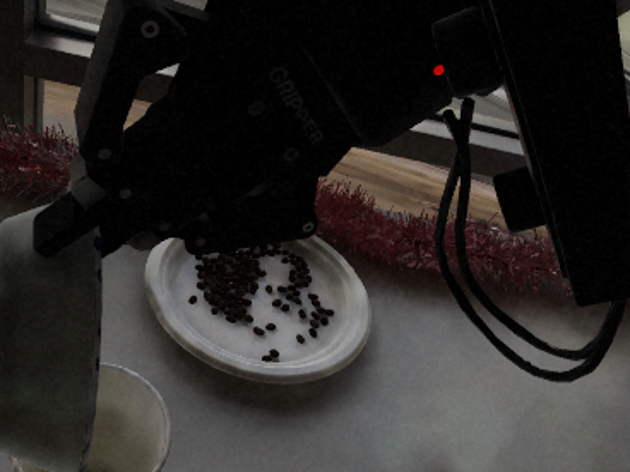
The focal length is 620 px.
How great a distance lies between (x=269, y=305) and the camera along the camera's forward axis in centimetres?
60.6

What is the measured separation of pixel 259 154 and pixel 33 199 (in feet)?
1.56

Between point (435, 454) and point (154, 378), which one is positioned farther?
point (435, 454)

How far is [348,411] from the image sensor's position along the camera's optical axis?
0.55 metres

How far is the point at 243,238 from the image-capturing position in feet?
0.85

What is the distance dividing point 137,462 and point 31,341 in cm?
19.9

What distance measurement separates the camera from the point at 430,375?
0.61m

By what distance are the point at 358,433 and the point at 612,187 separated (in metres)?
0.41

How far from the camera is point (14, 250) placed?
0.24m

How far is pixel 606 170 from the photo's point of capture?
163mm

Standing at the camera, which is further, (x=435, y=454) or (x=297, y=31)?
(x=435, y=454)

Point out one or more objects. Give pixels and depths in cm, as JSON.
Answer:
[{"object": "white plate", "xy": [331, 289], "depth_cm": 64.9}, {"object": "paper bowl", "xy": [62, 407], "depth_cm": 22.7}]

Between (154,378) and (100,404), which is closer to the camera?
(100,404)

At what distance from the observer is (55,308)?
22.6 cm

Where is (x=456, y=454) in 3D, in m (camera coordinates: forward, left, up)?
(0.548, -0.119, -0.186)

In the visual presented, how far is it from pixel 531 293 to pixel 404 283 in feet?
0.54

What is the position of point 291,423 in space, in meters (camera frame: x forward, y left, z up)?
(0.518, 0.020, -0.155)

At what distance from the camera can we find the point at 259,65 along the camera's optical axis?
20.8 centimetres
